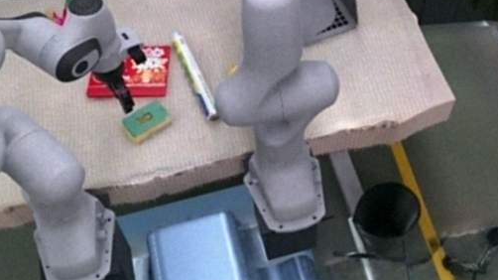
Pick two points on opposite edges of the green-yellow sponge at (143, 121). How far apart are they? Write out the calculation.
Physical size ≈ 11.0 cm
Endpoints: (126, 132), (164, 110)
Size in pixels = √((164 - 126)² + (132 - 110)²) = 44 px
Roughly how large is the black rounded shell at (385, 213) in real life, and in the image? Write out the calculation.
Physical size ≈ 23.7 cm
Endpoints: (361, 240), (409, 188)
Size in pixels = √((409 - 361)² + (240 - 188)²) = 71 px
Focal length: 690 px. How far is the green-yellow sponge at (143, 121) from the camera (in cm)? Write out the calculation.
Depth = focal length × physical size / size in pixels = 690 × 11.0 / 44 = 172.5 cm
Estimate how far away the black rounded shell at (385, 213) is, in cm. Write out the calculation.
Depth = focal length × physical size / size in pixels = 690 × 23.7 / 71 = 230.3 cm
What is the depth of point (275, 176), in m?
1.539
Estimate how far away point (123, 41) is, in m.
1.506
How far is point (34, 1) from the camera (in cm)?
205.8
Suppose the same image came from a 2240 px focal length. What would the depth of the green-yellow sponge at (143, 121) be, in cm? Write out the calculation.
Depth = focal length × physical size / size in pixels = 2240 × 11.0 / 44 = 560.0 cm
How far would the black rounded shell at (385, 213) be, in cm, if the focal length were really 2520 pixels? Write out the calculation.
Depth = focal length × physical size / size in pixels = 2520 × 23.7 / 71 = 841.2 cm
